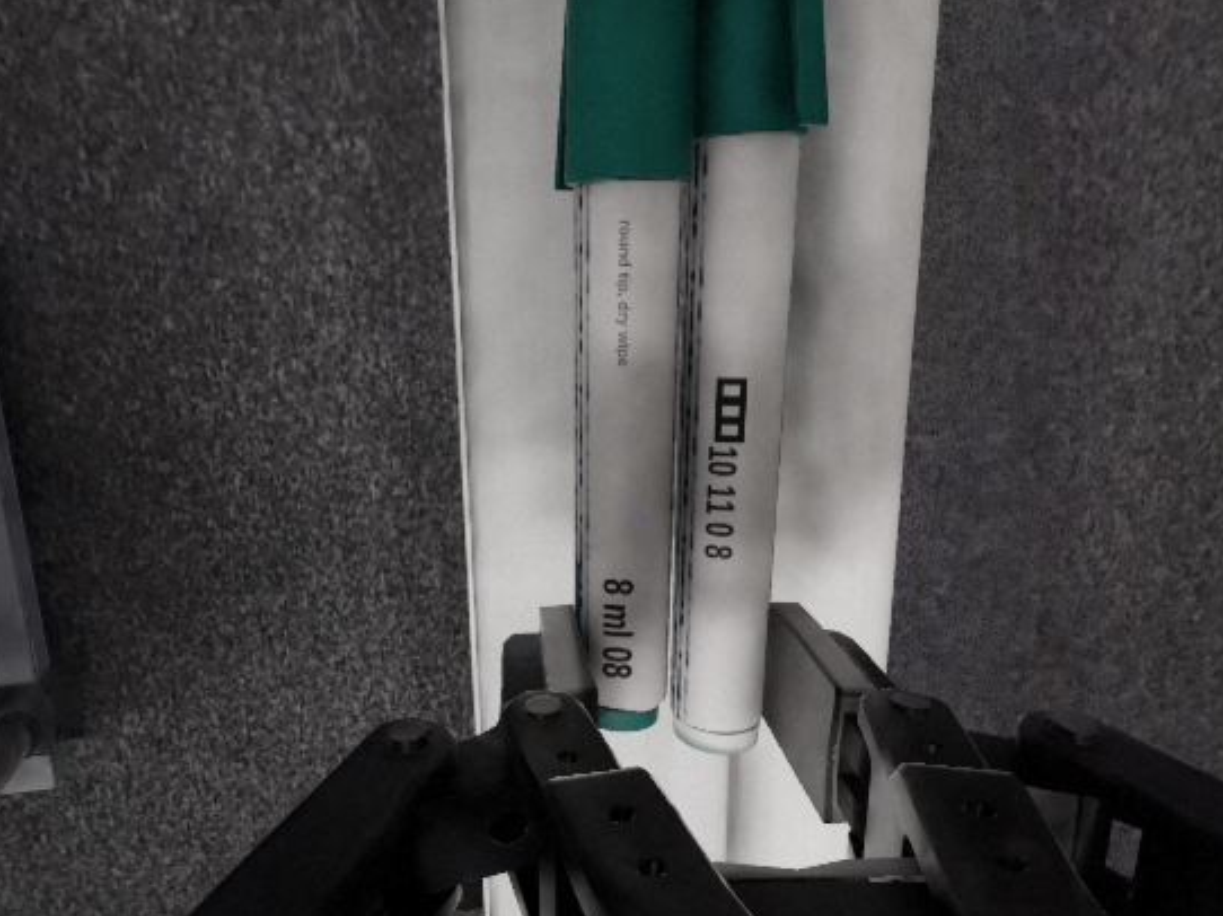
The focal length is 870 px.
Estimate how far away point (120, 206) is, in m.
0.88
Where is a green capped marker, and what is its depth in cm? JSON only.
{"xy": [750, 285], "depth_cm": 13.7}
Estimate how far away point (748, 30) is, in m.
0.13
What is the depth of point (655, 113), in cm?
12.8
